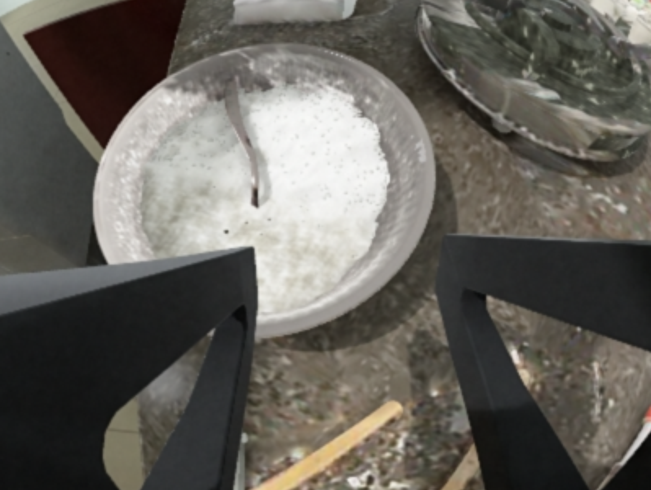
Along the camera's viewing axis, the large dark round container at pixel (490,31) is 212 mm out.
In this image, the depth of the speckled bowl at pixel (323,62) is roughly 212 mm.
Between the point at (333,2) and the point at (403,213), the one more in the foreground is the point at (403,213).
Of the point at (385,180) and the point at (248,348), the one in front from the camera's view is the point at (248,348).
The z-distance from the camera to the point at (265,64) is 219 mm.
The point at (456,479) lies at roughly 164 mm from the camera.
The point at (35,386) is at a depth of 14 mm.
